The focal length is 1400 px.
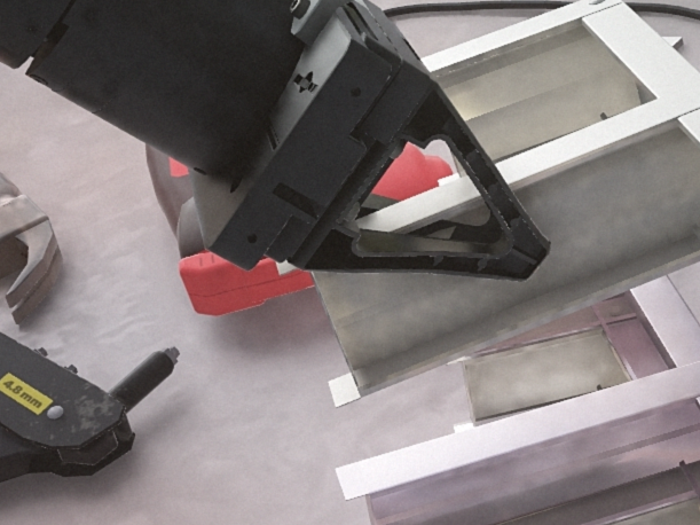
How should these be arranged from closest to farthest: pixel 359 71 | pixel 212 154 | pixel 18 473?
pixel 359 71 → pixel 212 154 → pixel 18 473

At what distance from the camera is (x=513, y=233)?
0.41 meters

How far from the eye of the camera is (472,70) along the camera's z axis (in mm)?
511

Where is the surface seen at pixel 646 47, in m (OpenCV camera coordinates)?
(0.095, -0.069, 0.449)

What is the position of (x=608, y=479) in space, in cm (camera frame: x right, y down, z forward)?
(9.3, 7.8, 50.4)

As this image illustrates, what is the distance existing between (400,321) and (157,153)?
1.452 feet

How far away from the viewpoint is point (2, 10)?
33.3 centimetres

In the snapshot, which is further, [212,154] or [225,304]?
[225,304]

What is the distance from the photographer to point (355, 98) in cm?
33.4

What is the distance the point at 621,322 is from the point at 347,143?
0.882 feet

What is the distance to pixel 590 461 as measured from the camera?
0.49 metres

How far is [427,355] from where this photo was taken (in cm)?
42.8

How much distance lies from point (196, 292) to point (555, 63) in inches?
11.97

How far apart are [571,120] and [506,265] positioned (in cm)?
13.0

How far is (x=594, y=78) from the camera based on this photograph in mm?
516

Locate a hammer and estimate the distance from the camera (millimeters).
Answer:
[5,218], 857 millimeters

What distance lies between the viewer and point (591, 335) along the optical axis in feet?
1.89

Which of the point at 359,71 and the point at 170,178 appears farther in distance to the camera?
the point at 170,178
